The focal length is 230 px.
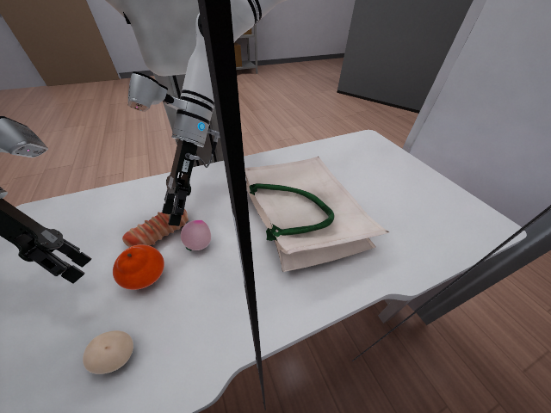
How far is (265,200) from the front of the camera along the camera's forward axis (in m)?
0.545

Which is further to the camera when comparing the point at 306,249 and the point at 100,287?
the point at 100,287

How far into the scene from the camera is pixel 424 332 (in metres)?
1.080

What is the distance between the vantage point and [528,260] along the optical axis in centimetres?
66.9

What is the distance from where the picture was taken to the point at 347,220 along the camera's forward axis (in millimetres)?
508

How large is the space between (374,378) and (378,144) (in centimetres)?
95.7

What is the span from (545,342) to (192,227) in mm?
1660

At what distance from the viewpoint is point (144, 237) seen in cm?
48.8

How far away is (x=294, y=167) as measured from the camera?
65.3cm

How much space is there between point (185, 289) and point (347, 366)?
0.894 meters

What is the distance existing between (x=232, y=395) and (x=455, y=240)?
3.186ft

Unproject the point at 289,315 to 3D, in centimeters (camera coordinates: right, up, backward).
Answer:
(2.6, -20.0, -41.6)

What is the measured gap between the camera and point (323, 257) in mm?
484

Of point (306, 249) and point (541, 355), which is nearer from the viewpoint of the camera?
point (306, 249)

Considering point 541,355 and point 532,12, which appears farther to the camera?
point 541,355

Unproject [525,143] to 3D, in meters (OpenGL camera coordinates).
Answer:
(0.654, 0.166, -0.594)

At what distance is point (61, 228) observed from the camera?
0.546 m
